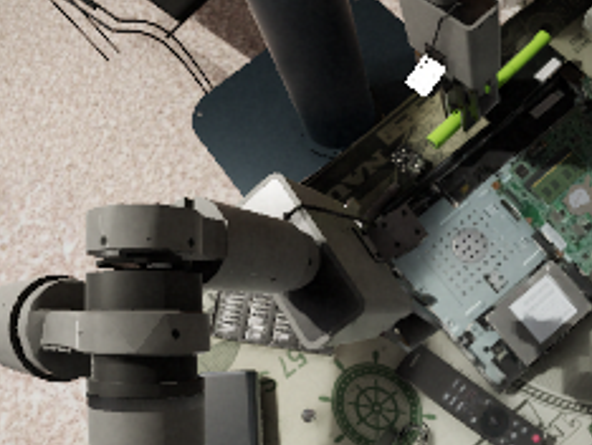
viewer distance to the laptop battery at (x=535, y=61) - 71.7 cm
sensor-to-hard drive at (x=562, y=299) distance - 65.6 cm
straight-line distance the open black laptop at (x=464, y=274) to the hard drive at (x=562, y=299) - 11.2 cm
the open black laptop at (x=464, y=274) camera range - 69.6 cm
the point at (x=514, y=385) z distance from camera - 66.2 cm
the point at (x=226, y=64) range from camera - 179.2 cm
